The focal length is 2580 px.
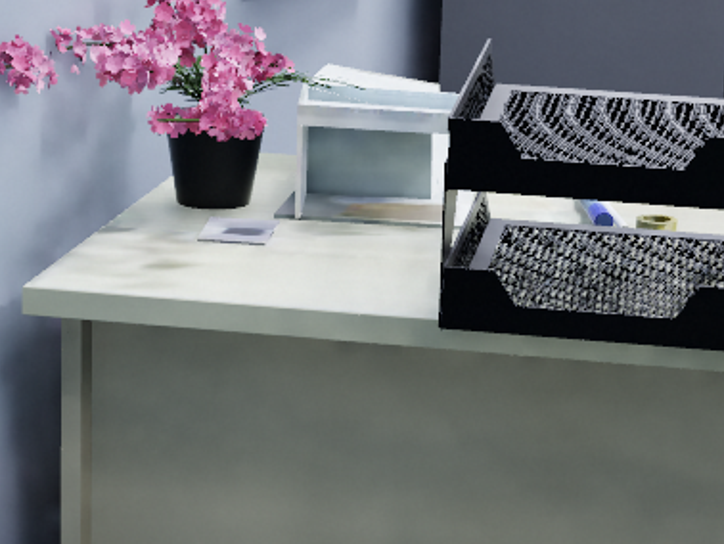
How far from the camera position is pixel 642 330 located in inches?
79.64

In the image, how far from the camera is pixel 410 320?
210.9cm

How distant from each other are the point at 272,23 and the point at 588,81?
101.3 centimetres

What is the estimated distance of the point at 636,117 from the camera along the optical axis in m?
2.252

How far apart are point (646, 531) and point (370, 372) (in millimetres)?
268

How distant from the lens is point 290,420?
7.279 ft

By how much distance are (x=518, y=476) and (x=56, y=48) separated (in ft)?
1.841

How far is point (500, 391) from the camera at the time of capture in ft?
7.142

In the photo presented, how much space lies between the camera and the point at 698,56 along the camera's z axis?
13.229 feet

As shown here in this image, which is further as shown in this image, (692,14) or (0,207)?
(692,14)

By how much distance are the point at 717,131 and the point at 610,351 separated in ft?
0.818

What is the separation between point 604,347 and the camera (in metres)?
2.085

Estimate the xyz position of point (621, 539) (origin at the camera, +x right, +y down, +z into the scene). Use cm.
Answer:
(22.0, 22.6, 218.8)

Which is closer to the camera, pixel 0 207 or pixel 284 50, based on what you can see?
pixel 0 207

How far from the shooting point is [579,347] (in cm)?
208.9

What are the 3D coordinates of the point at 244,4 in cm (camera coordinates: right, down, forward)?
(-13.8, -31.3, 301.3)

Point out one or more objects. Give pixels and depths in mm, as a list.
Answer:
- small white card (257, 234): 2355 mm

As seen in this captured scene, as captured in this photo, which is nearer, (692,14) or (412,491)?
(412,491)
